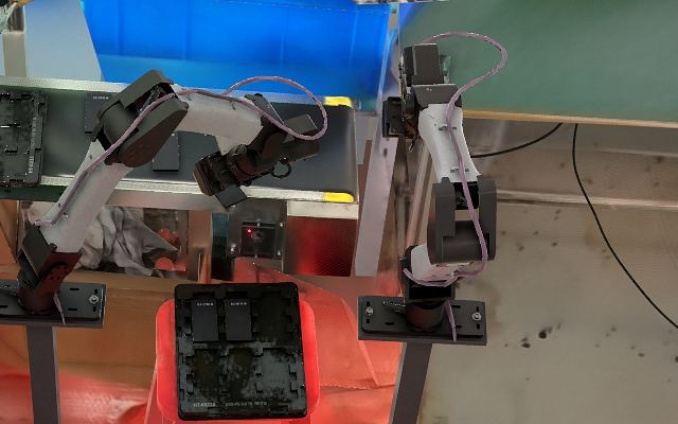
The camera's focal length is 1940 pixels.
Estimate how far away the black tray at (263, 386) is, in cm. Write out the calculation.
Real size ≈ 22.1 cm
Opposite edges: (175, 351), (302, 347)
Size in pixels = √((302 - 175)² + (351 - 347)²) = 127 px
Depth = focal length × real size / size in pixels = 1940 × 22.1 / 127 = 337.6 cm
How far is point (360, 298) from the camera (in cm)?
318.9
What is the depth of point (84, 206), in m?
2.972
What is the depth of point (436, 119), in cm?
290.5
